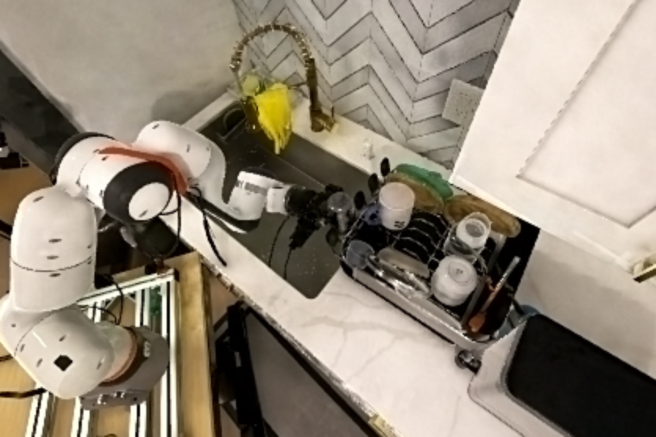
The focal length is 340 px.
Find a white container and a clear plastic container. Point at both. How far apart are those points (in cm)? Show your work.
White container: pixel (392, 205), depth ≈ 78.2 cm
Clear plastic container: pixel (529, 426), depth ≈ 55.3 cm
Offset across the image ≈ 39.0 cm
Depth offset = 78.2 - 55.3 = 22.9 cm
Straight-line distance = sqrt(offset across the image^2 + depth offset^2) = sqrt(39.0^2 + 22.9^2) = 45.2 cm
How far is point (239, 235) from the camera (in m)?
1.195
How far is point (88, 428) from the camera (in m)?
0.819
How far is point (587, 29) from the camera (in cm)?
29.3
